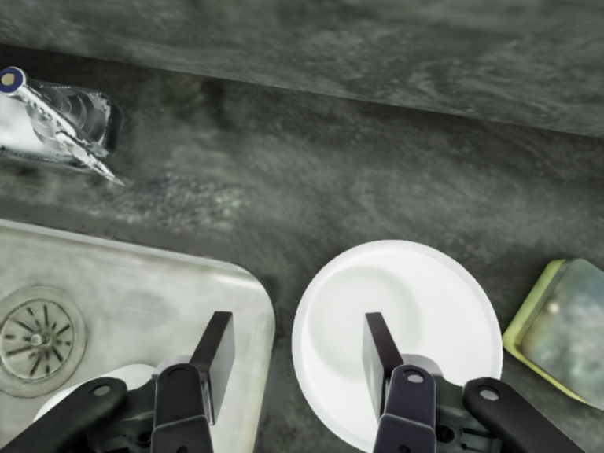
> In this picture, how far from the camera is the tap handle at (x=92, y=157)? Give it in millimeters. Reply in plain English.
The camera sees the tap handle at (x=92, y=157) at a depth of 122 mm.
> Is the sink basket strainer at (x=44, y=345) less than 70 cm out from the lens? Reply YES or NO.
YES
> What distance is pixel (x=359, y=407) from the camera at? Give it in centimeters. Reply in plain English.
From where the picture was taken, pixel (x=359, y=407) is about 15.6 cm away.
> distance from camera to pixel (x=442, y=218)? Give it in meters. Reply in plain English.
The distance between the lens and pixel (x=442, y=218) is 0.227 m.
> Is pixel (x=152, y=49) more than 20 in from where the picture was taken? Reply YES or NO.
NO
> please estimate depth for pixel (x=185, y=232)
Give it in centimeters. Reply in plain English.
The estimated depth of pixel (x=185, y=232) from the camera is 22.8 cm.
